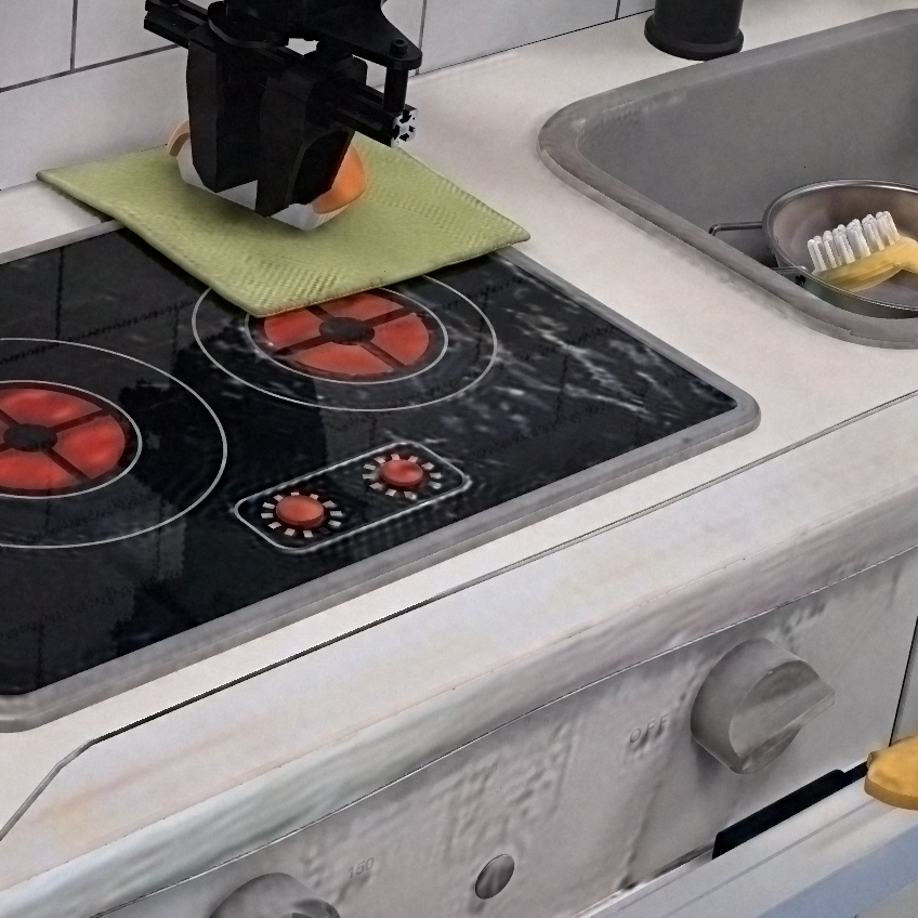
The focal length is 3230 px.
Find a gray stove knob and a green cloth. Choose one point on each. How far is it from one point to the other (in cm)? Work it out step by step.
Gray stove knob: at (766, 676), depth ≈ 92.7 cm
Green cloth: at (169, 211), depth ≈ 100.7 cm
Difference in the image plane ≈ 23.0 cm
Depth difference = 100.7 - 92.7 = 8.0 cm
Straight-line distance = √(difference in the image plane² + depth difference²) = √(23.0² + 8.0²) = 24.4 cm
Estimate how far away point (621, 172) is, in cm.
114.0
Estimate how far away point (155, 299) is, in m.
0.967
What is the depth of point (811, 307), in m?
1.022
